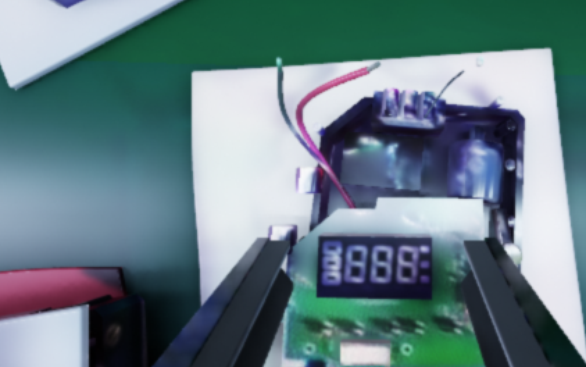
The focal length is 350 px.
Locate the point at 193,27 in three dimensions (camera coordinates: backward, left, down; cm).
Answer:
(-23.0, 5.5, -9.8)

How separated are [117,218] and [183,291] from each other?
5.6cm

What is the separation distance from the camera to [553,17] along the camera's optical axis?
0.168 meters

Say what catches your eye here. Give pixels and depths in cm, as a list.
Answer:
- green circuit board [413, 319]: 14.3 cm

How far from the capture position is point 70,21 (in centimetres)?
24.6

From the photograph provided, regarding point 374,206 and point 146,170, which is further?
point 146,170

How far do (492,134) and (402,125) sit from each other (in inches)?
2.28

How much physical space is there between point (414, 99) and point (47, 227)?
21.6 centimetres

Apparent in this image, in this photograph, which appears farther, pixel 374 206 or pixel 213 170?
pixel 213 170

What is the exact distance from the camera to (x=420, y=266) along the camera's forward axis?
0.435ft

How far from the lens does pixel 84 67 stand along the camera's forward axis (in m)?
0.247

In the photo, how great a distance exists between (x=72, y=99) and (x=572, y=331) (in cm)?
31.1

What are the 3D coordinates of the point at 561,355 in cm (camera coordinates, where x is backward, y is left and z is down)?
(-6.8, -5.9, 3.8)

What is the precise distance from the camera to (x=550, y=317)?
0.077 m

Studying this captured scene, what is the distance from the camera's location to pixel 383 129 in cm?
17.4

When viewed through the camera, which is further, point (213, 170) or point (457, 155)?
point (213, 170)

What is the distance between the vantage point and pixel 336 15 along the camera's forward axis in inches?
8.10

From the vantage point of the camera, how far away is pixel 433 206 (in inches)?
5.53
